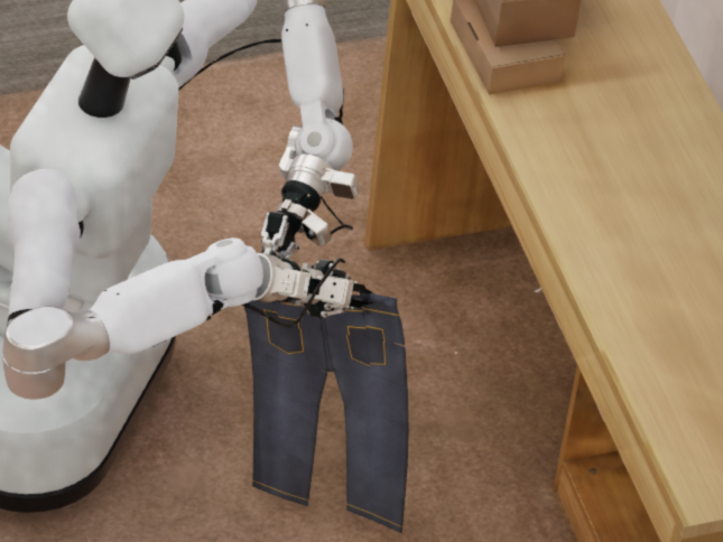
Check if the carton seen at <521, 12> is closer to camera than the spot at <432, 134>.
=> yes
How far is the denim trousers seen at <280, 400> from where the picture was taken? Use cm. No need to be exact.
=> 475
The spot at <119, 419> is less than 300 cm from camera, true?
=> no
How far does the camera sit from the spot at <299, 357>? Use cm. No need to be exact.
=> 466
